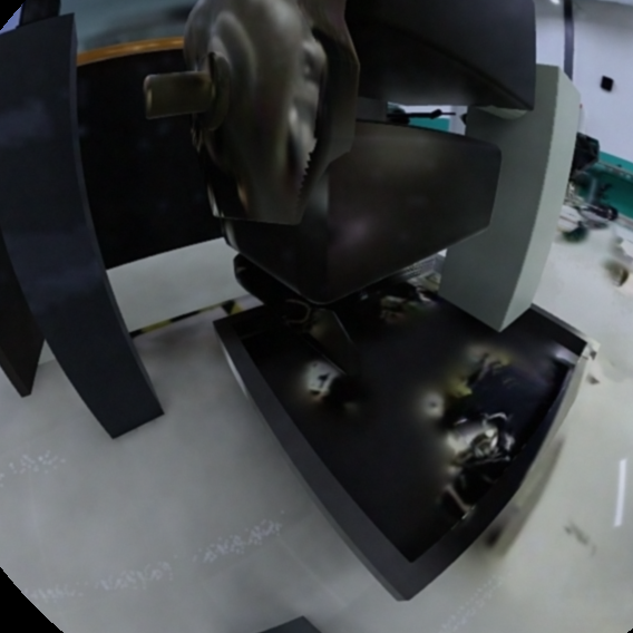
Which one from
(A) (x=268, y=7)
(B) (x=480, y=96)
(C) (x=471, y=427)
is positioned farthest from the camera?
(C) (x=471, y=427)

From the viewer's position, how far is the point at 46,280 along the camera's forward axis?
0.327m

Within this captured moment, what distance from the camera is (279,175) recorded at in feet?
0.594

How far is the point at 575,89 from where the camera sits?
0.287 meters

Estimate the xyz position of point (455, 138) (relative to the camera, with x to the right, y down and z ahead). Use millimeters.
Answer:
(138, -180, 244)

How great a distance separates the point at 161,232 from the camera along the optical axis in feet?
2.029

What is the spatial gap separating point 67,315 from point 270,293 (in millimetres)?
390

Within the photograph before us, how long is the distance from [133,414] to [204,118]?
0.579 metres

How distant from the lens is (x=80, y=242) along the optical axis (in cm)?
34.6

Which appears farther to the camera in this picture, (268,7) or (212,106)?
(212,106)

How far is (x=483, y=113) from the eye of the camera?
0.395 metres

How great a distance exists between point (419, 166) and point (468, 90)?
0.171 m

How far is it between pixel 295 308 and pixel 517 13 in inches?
23.69

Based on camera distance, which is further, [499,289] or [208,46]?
[499,289]

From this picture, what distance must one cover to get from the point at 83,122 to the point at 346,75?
615 mm

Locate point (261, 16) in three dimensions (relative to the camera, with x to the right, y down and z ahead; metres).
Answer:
(-0.040, -0.180, 0.115)

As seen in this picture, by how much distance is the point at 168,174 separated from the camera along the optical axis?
560 mm

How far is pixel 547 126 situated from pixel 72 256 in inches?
30.09

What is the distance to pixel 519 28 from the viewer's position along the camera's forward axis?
0.577 ft

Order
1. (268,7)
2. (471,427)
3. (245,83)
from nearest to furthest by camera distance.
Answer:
(268,7) → (245,83) → (471,427)

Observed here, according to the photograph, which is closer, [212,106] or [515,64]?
[212,106]

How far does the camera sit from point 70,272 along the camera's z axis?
0.352m

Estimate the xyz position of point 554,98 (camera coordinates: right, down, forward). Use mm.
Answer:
(364, -339, 272)
